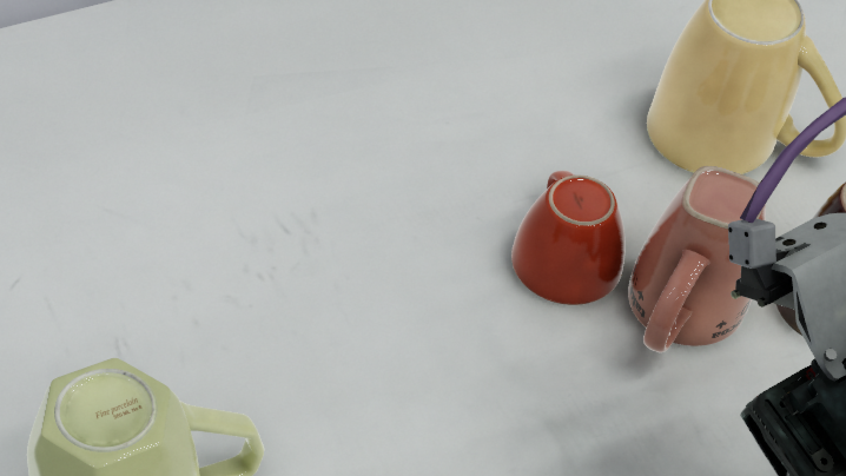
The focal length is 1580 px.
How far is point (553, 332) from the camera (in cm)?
90.9
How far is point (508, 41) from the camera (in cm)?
104.2
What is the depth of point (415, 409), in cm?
87.6
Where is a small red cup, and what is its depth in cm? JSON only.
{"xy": [556, 262], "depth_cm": 89.8}
